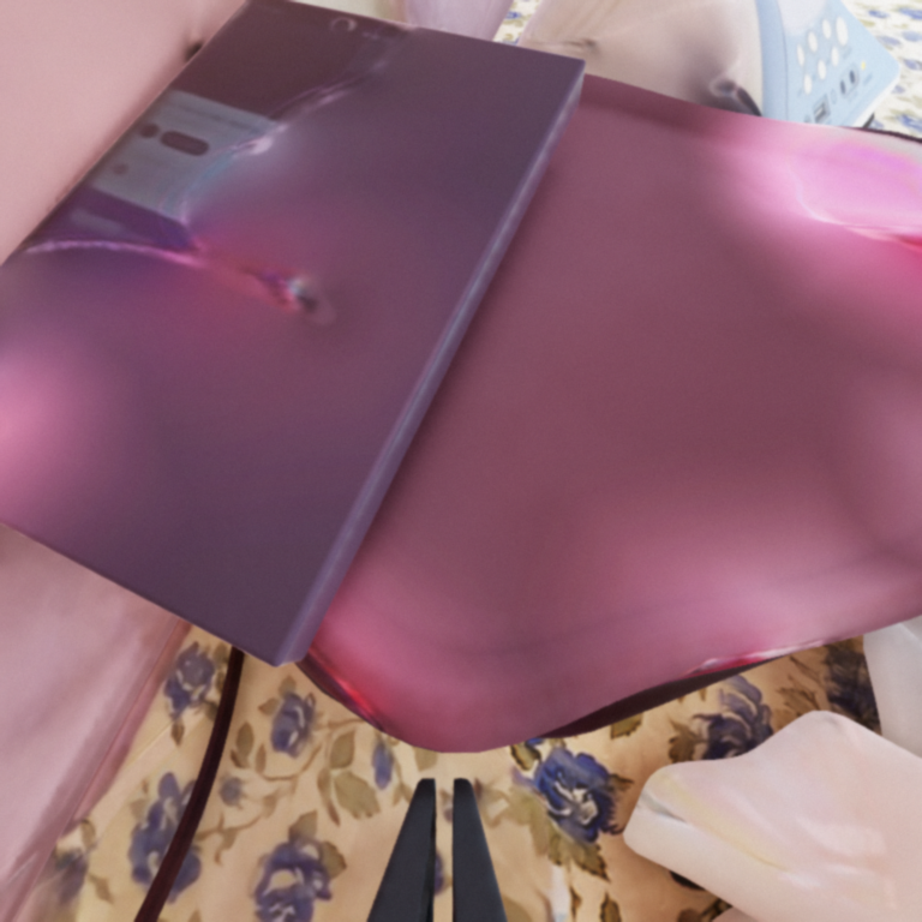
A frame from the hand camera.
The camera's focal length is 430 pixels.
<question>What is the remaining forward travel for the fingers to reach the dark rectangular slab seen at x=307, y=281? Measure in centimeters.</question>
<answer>Looks like 5 cm.</answer>
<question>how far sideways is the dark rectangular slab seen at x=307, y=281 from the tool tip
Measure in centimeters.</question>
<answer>About 3 cm to the left, I think.</answer>
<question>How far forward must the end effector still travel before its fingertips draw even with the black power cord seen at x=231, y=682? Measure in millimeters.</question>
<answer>Approx. 57 mm.</answer>
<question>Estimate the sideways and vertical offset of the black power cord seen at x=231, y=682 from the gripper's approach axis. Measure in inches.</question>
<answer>Go 3 in to the left and 1 in down.</answer>
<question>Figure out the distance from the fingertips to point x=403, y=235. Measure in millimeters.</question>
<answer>125 mm.</answer>
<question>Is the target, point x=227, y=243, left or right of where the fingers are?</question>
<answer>left</answer>
